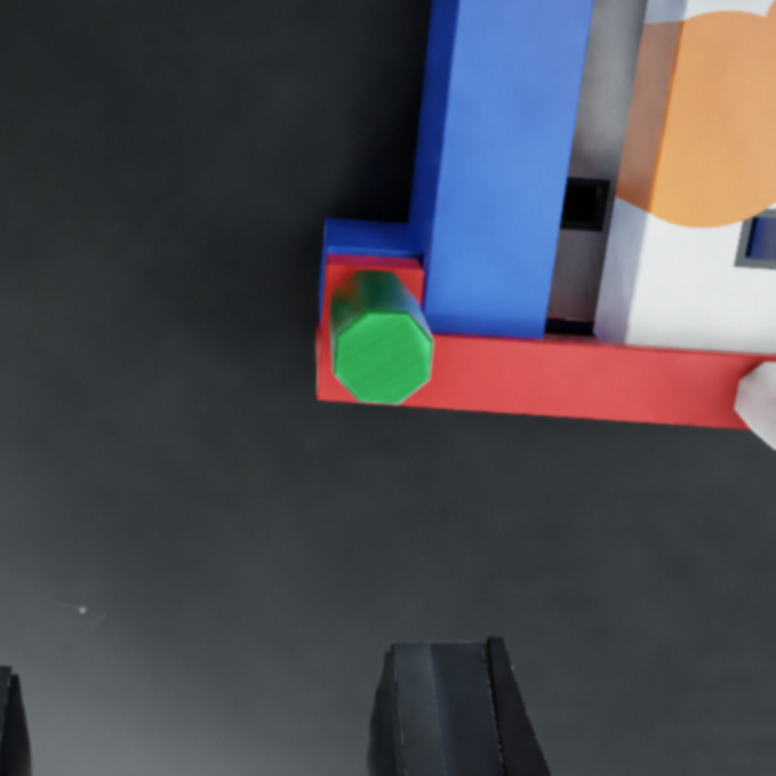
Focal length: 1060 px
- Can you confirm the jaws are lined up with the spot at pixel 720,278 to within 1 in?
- no
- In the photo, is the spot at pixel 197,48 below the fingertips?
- no
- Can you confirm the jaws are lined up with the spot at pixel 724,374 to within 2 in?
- no
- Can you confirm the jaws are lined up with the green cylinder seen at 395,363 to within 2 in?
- yes
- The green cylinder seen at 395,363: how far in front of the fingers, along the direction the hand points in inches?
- about 1.9 in
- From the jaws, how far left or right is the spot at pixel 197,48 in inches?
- left 0.2 in
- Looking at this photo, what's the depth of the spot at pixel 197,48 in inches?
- about 8.3 in
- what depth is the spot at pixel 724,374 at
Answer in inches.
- about 7.0 in
